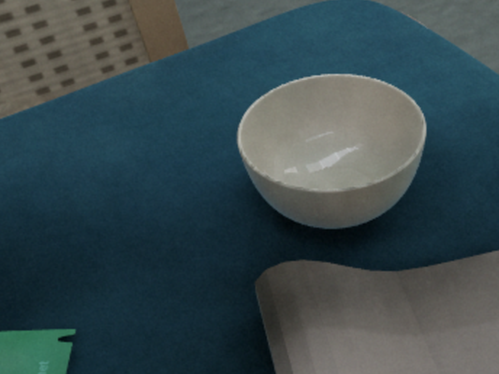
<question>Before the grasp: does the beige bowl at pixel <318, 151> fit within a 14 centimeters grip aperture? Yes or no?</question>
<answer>Yes.</answer>
